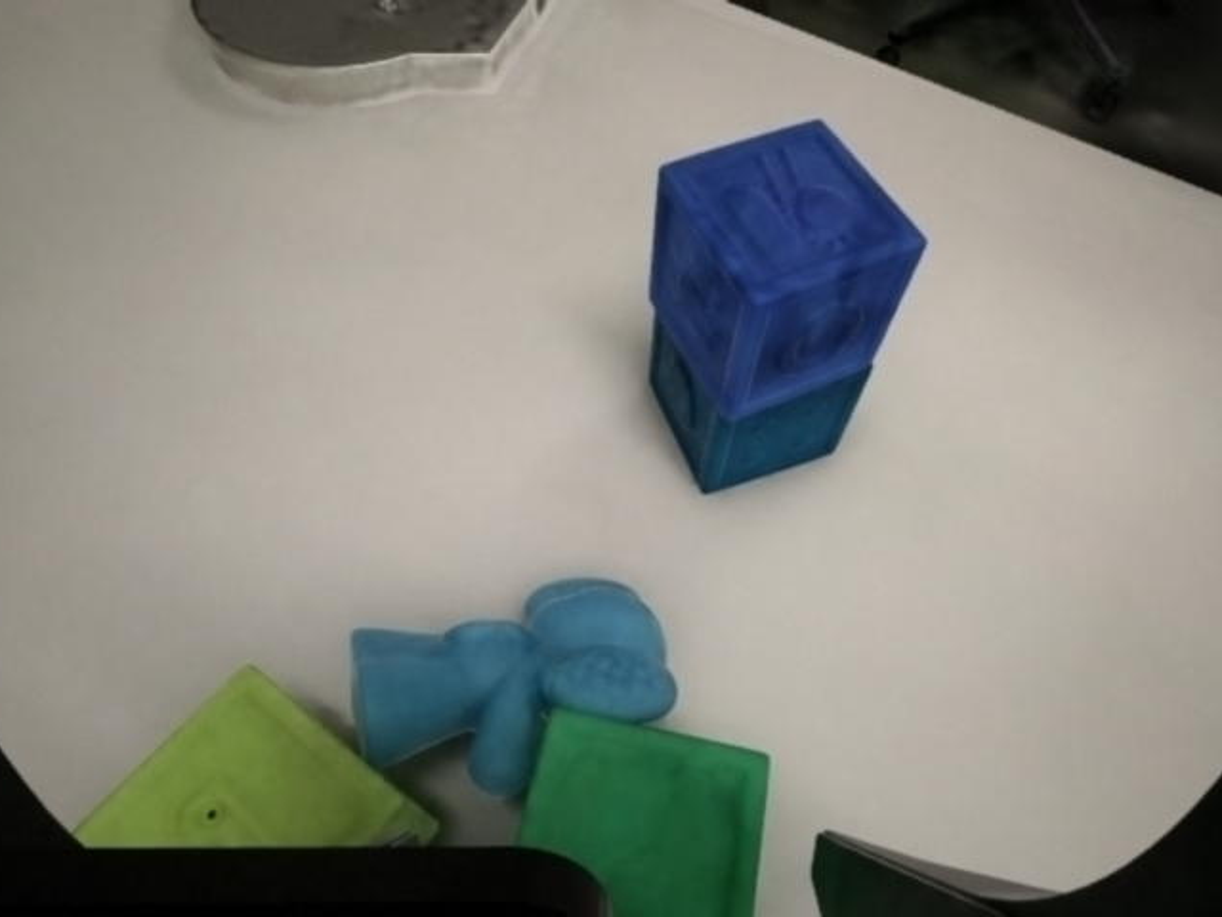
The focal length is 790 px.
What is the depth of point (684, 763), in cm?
18.9
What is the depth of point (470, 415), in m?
0.30
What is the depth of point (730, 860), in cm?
17.9
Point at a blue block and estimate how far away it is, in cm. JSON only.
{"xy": [774, 272], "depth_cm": 19.9}
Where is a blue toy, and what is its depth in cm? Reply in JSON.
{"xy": [598, 637], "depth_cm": 21.8}
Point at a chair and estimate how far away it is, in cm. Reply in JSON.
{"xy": [1106, 73], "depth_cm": 154.2}
